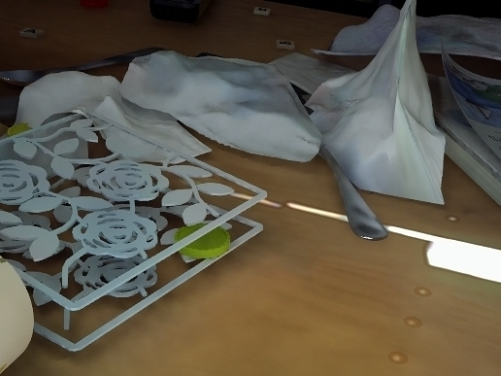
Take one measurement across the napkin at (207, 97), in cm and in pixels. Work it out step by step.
Real span: about 14.8 cm
Edge pixels: (122, 80), (311, 118)
Span in the image = sqrt((311 - 122)^2 + (118 - 80)^2) = 193 px
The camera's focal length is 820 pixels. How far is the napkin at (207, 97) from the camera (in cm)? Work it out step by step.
Distance = focal length * real span / span in the image = 820 * 14.8 / 193 = 62.9 cm
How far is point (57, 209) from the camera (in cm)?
50.2
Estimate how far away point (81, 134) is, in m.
0.522
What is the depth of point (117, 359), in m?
0.394
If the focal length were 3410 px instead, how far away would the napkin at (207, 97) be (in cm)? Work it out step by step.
Distance = focal length * real span / span in the image = 3410 * 14.8 / 193 = 261.5 cm
